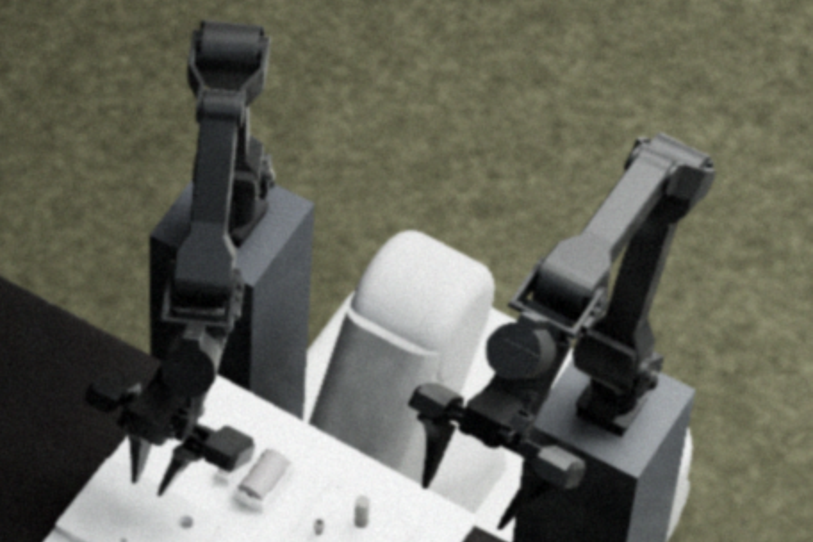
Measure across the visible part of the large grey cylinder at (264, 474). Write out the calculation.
Real size ~ 6.0 cm
Opposite edges: (249, 495), (281, 454)
Apparent size = sqrt((281 - 249)**2 + (495 - 454)**2) = 52 px
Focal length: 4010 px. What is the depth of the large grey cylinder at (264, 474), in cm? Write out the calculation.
Distance from the camera = focal length * real size / apparent size = 4010 * 6.0 / 52 = 462.7 cm
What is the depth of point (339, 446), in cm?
447.5
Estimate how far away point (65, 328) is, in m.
4.57
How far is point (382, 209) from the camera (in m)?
5.64
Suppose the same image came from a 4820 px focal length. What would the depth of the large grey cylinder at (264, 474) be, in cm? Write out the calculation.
Distance from the camera = focal length * real size / apparent size = 4820 * 6.0 / 52 = 556.2 cm
